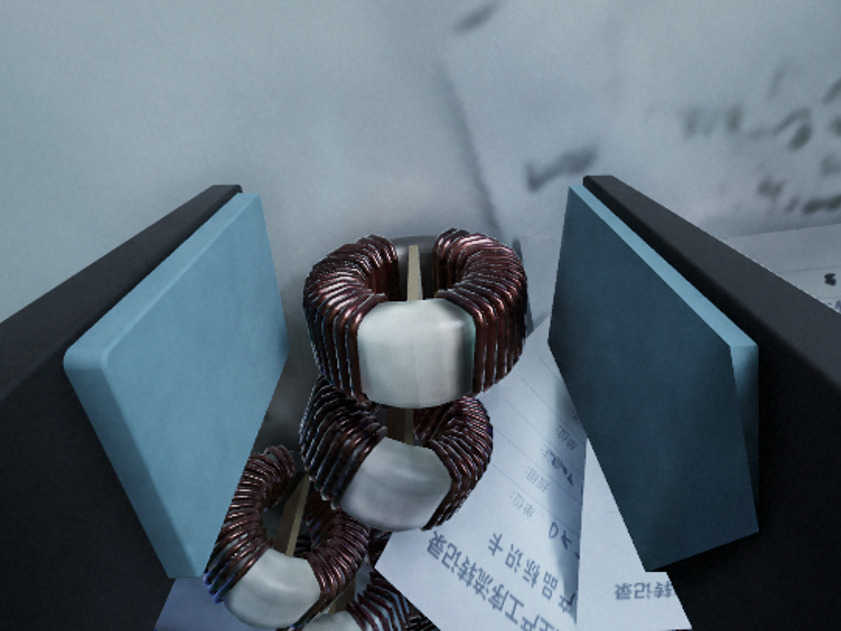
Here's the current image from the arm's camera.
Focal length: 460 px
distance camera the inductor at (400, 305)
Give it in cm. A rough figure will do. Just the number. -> 6
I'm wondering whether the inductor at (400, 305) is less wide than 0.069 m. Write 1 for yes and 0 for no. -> 1
